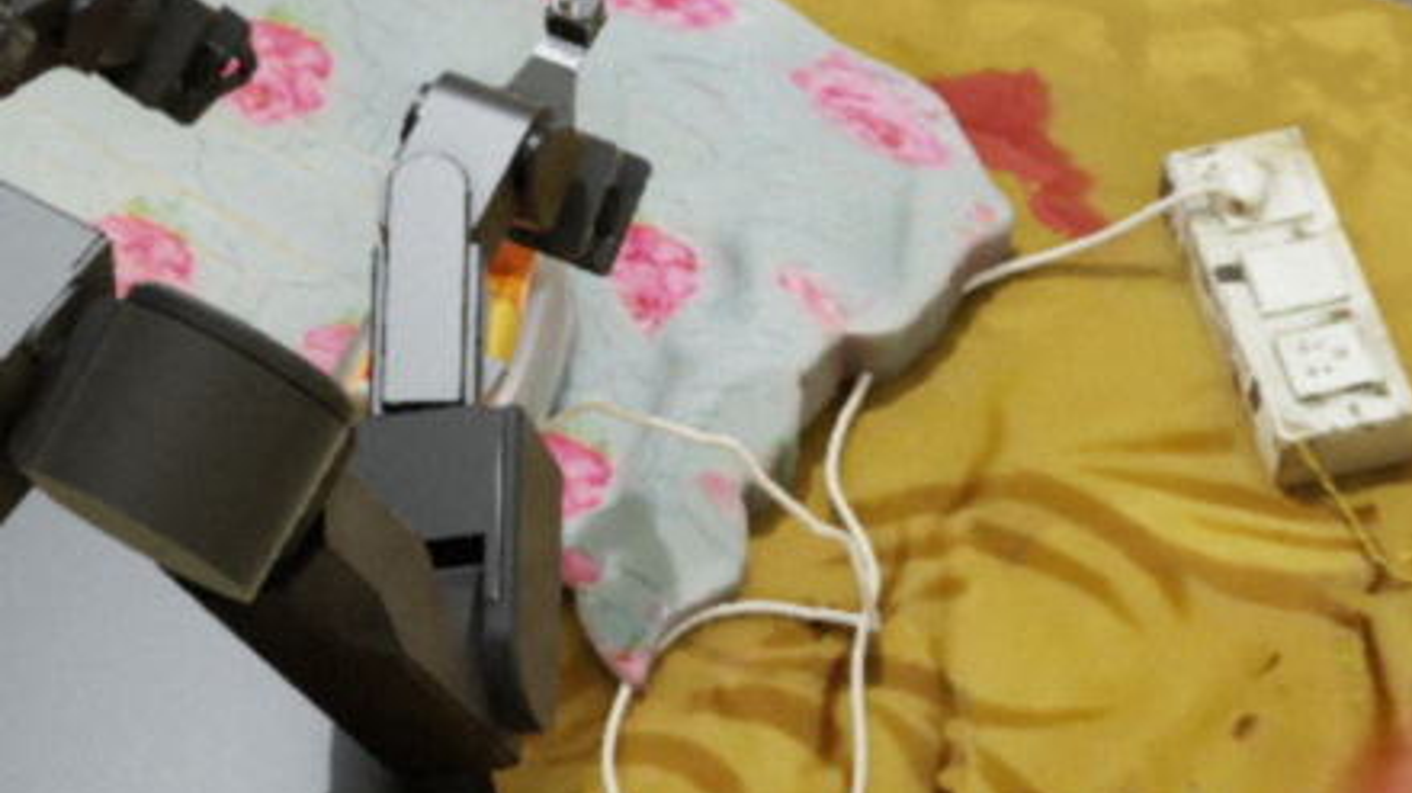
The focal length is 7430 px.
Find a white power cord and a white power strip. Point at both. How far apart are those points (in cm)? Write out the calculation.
White power cord: at (871, 585), depth: about 415.6 cm
White power strip: at (1326, 393), depth: about 423.4 cm
Offset in the image plane: about 27.9 cm
Depth offset = 423.4 - 415.6 = 7.8 cm
Straight-line distance = sqrt(offset in the image plane^2 + depth offset^2) = sqrt(27.9^2 + 7.8^2) = 29.0 cm
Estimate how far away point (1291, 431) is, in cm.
422.2
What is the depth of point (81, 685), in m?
3.836
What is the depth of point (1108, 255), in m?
4.349
